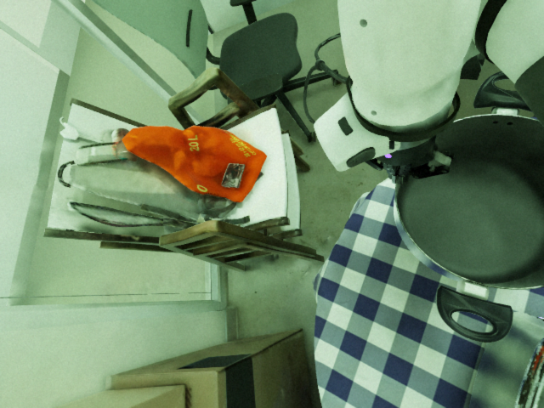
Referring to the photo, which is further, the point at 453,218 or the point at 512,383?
the point at 453,218

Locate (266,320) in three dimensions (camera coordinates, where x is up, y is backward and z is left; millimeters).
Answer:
(-583, -1379, 28)

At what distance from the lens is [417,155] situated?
30.6 cm

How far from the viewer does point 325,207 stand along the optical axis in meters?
1.44

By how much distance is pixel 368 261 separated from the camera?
1.941ft

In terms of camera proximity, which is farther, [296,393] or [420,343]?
[296,393]

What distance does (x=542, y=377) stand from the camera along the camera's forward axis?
12.48 inches

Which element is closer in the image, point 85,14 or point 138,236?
point 138,236

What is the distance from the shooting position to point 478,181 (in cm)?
47.4

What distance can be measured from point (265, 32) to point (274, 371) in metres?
1.47

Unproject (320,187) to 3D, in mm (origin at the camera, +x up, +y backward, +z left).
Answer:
(89, -1480, -262)

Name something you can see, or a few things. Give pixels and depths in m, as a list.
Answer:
- orange bag (224, 163): 0.988 m
- wooden armchair (207, 252): 0.919 m
- rucksack (152, 180): 0.910 m

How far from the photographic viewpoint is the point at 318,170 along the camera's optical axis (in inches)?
59.63

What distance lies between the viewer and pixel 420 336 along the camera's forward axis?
0.52m

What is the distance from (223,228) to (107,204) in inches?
18.10

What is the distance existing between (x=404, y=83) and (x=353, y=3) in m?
0.06

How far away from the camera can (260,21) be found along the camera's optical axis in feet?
4.62

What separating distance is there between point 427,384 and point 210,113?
74.01 inches
